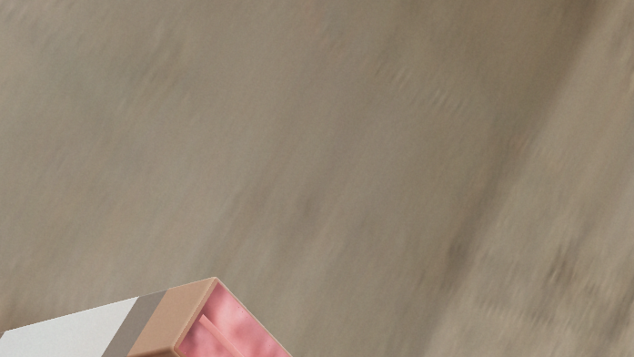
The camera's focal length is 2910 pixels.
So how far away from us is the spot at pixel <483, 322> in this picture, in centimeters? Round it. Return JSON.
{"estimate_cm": 60}
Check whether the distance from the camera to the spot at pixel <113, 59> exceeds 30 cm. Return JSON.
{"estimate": true}
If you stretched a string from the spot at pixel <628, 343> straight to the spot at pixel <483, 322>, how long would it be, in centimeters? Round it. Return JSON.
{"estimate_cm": 4}
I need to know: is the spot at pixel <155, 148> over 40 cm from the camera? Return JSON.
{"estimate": true}
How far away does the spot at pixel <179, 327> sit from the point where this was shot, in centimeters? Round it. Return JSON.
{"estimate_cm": 44}
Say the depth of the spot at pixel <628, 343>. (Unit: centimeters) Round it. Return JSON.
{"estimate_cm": 62}
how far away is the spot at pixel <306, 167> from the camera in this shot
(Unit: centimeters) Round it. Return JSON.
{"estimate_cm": 57}
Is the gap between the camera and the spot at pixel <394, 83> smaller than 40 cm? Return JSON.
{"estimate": false}
